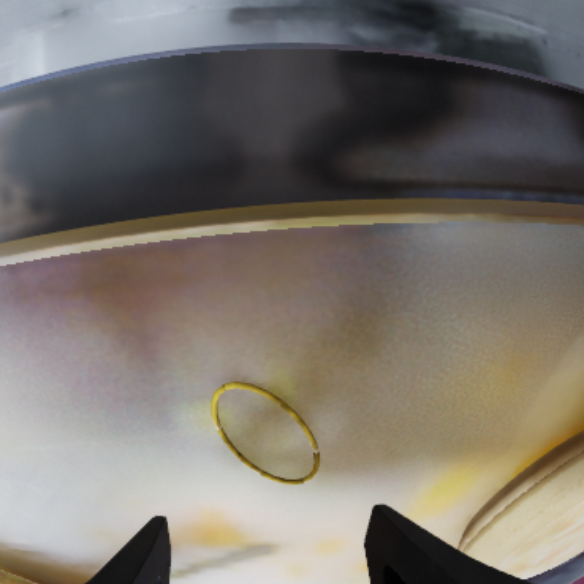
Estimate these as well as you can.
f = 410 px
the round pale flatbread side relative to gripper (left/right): right
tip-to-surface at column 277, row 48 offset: 0.1 cm to the right, 10.8 cm up and 1.5 cm forward
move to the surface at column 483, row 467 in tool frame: 8.5 cm to the right, 1.5 cm down and 3.6 cm forward
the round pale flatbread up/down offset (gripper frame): 2.2 cm down
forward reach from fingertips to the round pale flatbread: 1.2 cm
